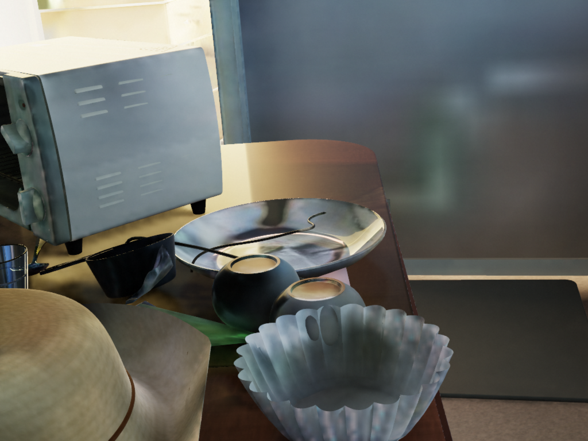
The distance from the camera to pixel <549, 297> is 96.1 inches.
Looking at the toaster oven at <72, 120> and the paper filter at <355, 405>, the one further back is the toaster oven.
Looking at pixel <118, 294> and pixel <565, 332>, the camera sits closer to pixel <118, 294>.
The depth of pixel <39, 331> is 17.5 inches.
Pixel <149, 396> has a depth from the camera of 20.4 inches.
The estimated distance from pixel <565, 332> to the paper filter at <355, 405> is 71.2 inches.
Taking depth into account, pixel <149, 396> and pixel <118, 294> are 9.7 inches apart.
